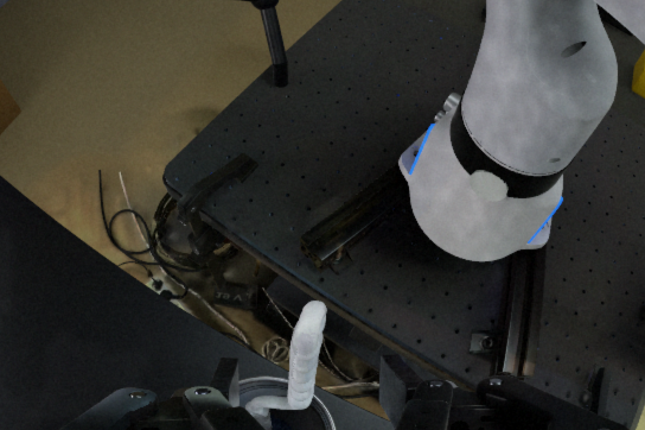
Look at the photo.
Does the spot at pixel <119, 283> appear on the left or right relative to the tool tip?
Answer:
Left.
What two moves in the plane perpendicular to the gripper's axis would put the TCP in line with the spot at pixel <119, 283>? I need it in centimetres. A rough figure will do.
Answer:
Left 21 cm, down 2 cm.
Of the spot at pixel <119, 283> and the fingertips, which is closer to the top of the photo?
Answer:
The spot at pixel <119, 283>.
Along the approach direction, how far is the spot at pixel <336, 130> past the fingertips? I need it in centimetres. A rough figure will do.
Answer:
39 cm.
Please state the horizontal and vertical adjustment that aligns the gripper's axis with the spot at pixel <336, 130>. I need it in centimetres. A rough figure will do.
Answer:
Right 6 cm, up 18 cm.
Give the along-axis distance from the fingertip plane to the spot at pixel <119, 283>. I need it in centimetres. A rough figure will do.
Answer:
35 cm.
